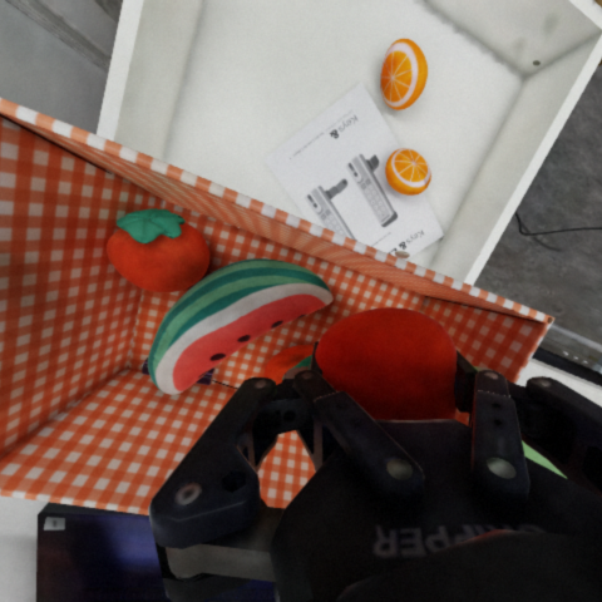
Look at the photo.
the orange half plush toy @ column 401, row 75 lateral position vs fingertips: Right: 4.6cm.
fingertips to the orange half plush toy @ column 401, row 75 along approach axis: 19.0cm.
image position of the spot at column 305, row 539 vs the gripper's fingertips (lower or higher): Lower.
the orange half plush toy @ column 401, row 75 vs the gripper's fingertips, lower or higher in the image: Higher.
